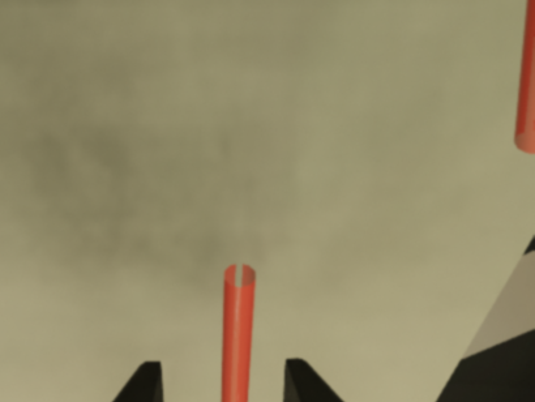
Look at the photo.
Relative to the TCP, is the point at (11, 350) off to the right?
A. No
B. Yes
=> A
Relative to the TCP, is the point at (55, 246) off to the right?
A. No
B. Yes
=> A
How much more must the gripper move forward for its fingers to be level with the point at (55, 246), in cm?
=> 1.2 cm
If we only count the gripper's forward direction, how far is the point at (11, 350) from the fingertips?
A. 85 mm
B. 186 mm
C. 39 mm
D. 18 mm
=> D
